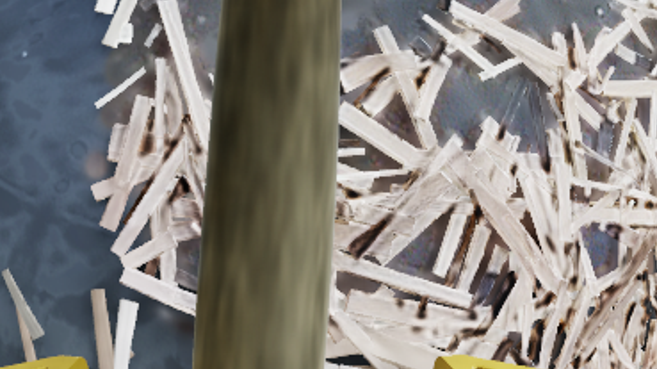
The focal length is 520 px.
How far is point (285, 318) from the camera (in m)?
0.09
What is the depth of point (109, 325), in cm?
24.7
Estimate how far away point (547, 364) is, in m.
0.24
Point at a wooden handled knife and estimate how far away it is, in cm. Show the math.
Pixel: (294, 11)
Edges: (204, 179), (336, 187)
Apparent size = √((336 - 204)² + (187 - 179)²) = 132 px
Actual size ≈ 2.5 cm
Distance = focal length × actual size / apparent size = 520 × 2.5 / 132 = 9.8 cm
